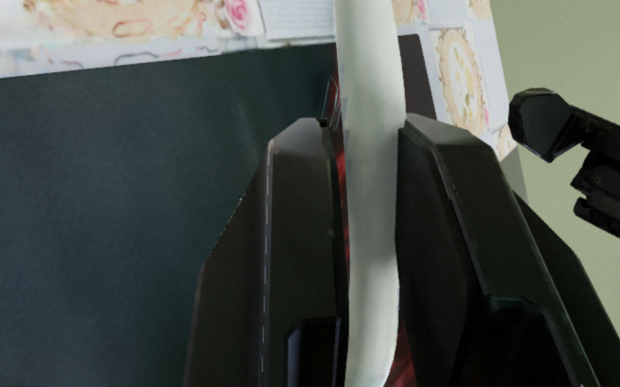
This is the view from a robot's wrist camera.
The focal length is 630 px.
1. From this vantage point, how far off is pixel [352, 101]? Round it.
About 4 in.
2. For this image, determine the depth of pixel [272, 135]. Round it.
About 12 in.
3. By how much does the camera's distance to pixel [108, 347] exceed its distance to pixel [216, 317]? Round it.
About 6 in.
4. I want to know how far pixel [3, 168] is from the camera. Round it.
About 7 in.
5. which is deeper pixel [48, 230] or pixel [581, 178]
Pixel [581, 178].
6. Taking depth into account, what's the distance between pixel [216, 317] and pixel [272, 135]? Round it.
About 10 in.
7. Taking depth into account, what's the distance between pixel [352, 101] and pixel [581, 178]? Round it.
About 11 in.
